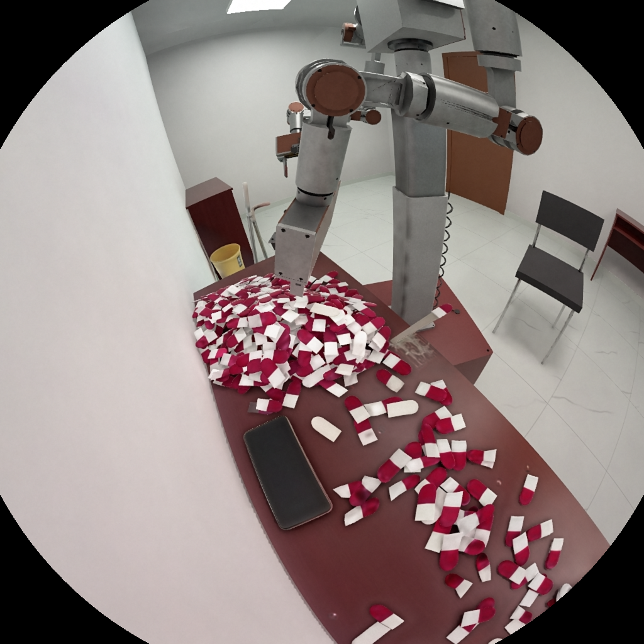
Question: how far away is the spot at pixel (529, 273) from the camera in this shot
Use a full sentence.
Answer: From the lens, the spot at pixel (529, 273) is about 93.4 centimeters away.

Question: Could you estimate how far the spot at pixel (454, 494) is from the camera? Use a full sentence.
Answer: The camera depth at the spot at pixel (454, 494) is 24.9 centimeters.

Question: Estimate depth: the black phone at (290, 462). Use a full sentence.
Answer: Measured from the camera, the black phone at (290, 462) is 32.2 centimeters away.

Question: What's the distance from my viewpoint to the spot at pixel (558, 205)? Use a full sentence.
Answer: The spot at pixel (558, 205) has a depth from the camera of 82.2 centimeters.

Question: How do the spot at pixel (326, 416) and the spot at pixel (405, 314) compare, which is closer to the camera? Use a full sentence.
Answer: When the spot at pixel (326, 416) and the spot at pixel (405, 314) are compared by distance to the camera, the closer is the spot at pixel (326, 416).

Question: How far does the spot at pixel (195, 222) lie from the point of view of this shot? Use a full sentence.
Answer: The distance from the camera to the spot at pixel (195, 222) is 173.2 centimeters.

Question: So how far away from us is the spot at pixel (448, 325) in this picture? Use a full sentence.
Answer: From where the picture was taken, the spot at pixel (448, 325) is about 100.9 centimeters away.

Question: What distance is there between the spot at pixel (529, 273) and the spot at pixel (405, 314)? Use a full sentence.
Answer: The spot at pixel (405, 314) lies at a distance from the spot at pixel (529, 273) of about 73.3 centimeters.

